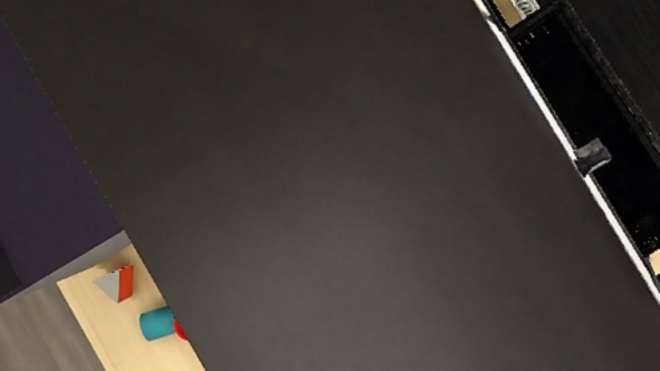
the black cabinet seen at (245, 97) observed depth - 1157mm
straight-line distance the black cabinet seen at (245, 97) to point (557, 168) - 289mm
estimated depth of point (385, 318) - 1152mm
point (223, 264) z distance from camera - 1176mm
point (557, 168) observed depth - 1111mm
direct distance point (345, 54)–point (407, 335) - 260mm
point (464, 145) camera depth - 1124mm
point (302, 277) depth estimate - 1163mm
